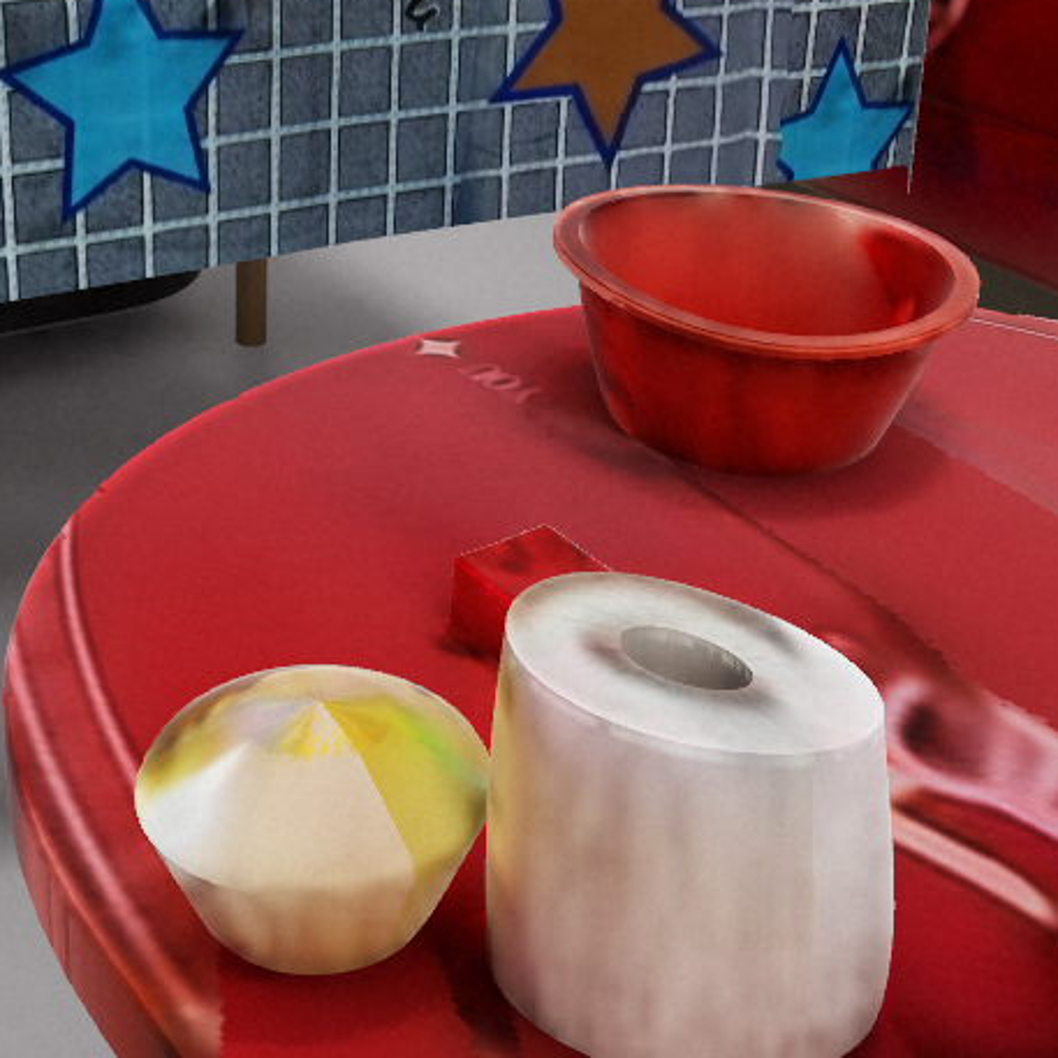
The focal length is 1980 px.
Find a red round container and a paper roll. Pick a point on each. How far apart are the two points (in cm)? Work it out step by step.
Red round container: pixel (827, 343), depth ≈ 75.8 cm
Paper roll: pixel (695, 788), depth ≈ 47.0 cm
Difference in the image plane ≈ 15.4 cm
Depth difference = 75.8 − 47.0 = 28.8 cm
Total distance = √(difference in the image plane² + depth difference²) = √(15.4² + 28.8²) = 32.7 cm
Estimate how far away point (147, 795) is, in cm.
52.4
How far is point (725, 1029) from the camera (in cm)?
49.3
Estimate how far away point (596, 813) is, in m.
0.482
